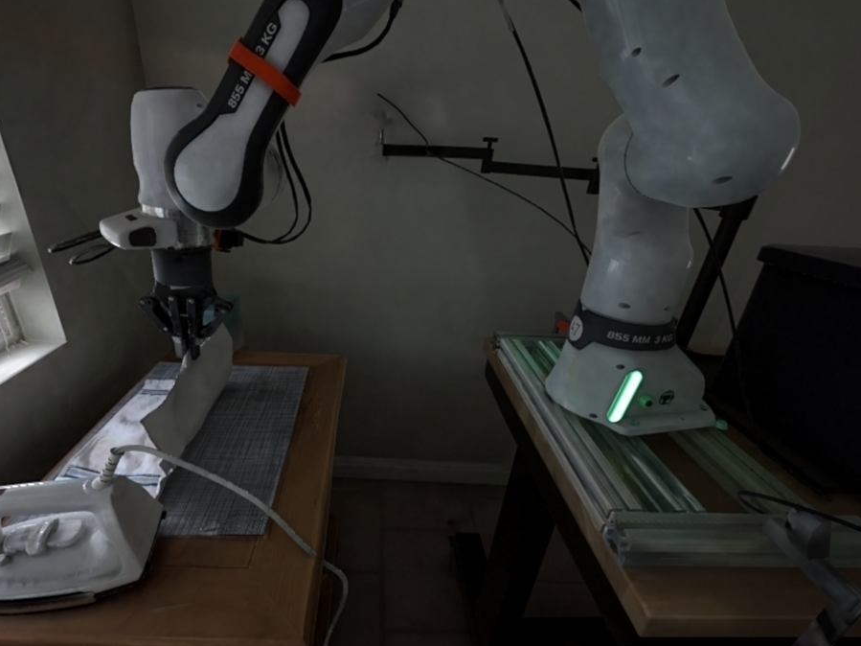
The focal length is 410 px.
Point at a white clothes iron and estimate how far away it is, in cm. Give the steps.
Position in the image: (52, 547)
Edge pixels: (24, 484), (57, 611)
Size in pixels = √((57 − 24)² + (611 − 484)²) = 131 px
Actual size ≈ 14.1 cm
Distance = focal length × actual size / size in pixels = 410 × 14.1 / 131 = 44.1 cm
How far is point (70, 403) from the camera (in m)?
0.770
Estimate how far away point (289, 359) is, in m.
0.965
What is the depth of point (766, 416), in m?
0.636
